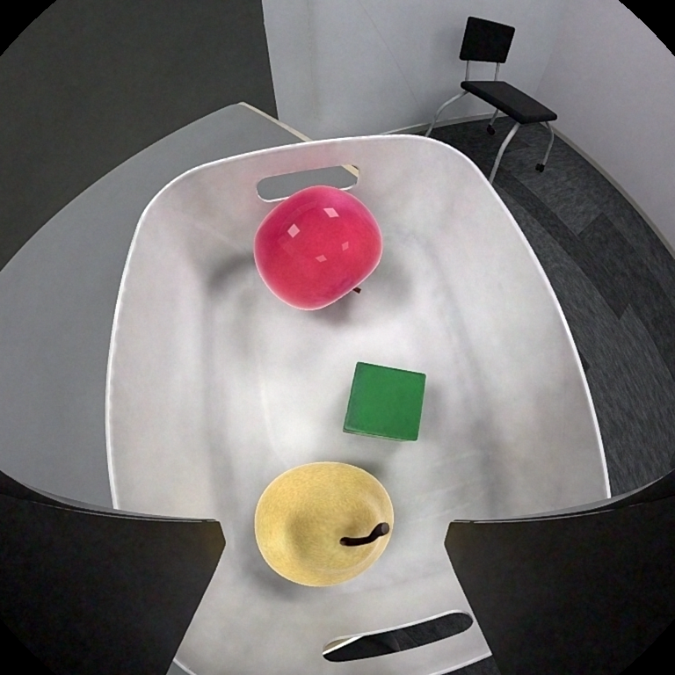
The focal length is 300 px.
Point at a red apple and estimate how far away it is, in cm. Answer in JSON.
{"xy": [334, 246], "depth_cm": 15.2}
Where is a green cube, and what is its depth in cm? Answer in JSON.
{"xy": [376, 388], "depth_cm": 15.8}
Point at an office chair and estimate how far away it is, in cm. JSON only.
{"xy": [476, 39], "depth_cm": 85.6}
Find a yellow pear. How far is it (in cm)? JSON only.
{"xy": [329, 532], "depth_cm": 9.4}
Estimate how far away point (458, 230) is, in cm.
19.0
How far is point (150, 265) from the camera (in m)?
0.147
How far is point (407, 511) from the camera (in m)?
0.168
